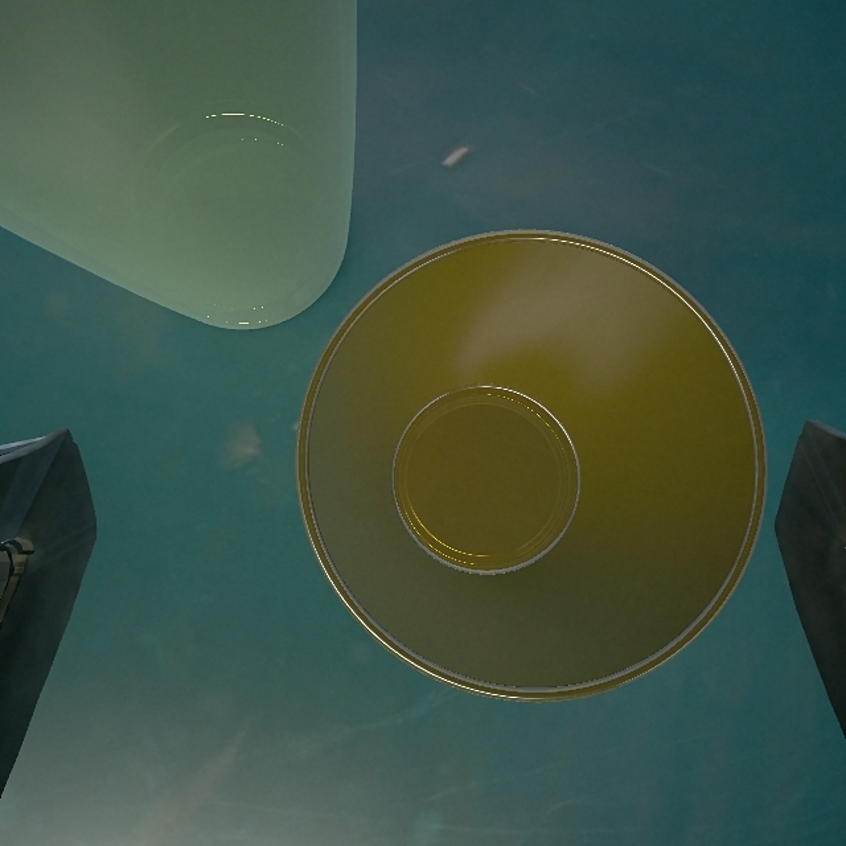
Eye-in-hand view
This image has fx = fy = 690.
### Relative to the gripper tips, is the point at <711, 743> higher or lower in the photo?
lower

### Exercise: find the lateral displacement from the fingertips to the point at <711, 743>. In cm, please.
7.2 cm to the right

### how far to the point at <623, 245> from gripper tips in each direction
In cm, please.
5.4 cm to the right, 0.1 cm up, 12.2 cm forward

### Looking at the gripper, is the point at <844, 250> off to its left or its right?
right

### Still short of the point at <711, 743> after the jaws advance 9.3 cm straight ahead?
no

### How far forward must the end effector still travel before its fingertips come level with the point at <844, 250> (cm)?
12.2 cm

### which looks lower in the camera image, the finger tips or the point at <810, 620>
the point at <810, 620>

